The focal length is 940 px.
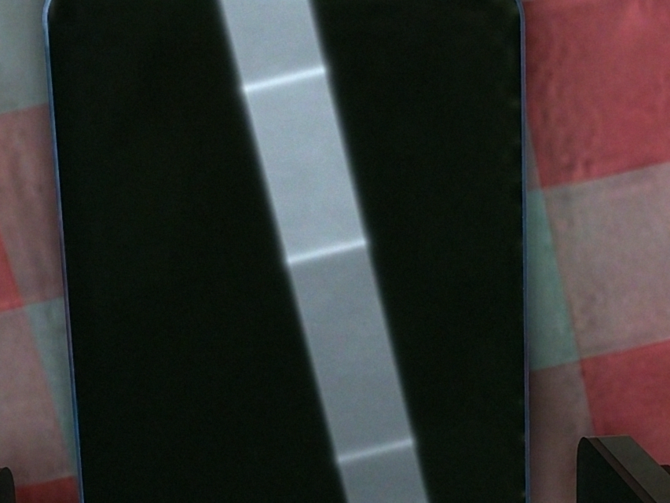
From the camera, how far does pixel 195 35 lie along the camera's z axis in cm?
14.1

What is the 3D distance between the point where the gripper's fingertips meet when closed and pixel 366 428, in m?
0.015

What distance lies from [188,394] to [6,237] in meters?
0.039

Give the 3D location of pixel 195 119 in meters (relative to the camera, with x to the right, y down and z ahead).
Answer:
(-0.021, -0.020, 0.143)

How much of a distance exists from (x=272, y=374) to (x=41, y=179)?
49 mm

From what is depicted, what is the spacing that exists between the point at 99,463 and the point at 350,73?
73 millimetres

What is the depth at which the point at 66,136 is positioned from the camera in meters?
0.142

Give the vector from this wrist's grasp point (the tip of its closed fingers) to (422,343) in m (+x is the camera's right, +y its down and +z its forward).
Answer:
(0.019, -0.024, 0.001)

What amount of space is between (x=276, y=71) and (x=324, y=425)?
57 mm

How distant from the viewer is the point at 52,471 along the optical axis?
0.160m

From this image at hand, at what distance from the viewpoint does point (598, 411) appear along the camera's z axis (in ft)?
0.535

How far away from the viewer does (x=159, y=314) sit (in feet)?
0.484

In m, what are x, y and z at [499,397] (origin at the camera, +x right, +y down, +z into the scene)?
(0.027, 0.024, 0.153)

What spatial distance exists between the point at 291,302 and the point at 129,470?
0.038 metres

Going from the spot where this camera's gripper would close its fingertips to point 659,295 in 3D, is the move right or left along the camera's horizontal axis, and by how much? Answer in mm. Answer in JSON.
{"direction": "right", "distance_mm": 61}

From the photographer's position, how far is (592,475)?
0.138m

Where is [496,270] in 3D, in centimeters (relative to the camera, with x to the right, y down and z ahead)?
(2.6, 0.3, 14.9)

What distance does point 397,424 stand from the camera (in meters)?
0.153

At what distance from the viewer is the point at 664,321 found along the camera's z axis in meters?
0.161

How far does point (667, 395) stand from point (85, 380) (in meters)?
0.098

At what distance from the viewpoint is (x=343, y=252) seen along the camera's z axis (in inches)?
5.80
